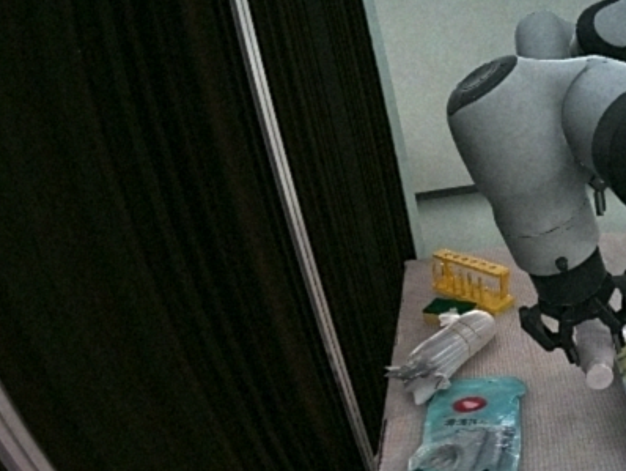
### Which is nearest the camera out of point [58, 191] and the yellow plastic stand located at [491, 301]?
Point [58, 191]

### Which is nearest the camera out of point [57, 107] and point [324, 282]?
Point [57, 107]

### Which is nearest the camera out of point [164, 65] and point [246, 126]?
Point [164, 65]

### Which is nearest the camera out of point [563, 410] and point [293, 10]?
Point [563, 410]

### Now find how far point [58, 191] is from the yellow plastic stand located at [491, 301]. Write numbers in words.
Eighty-two centimetres

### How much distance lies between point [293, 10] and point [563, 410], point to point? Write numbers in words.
One hundred eight centimetres

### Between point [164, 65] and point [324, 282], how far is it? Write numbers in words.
Eighty-four centimetres

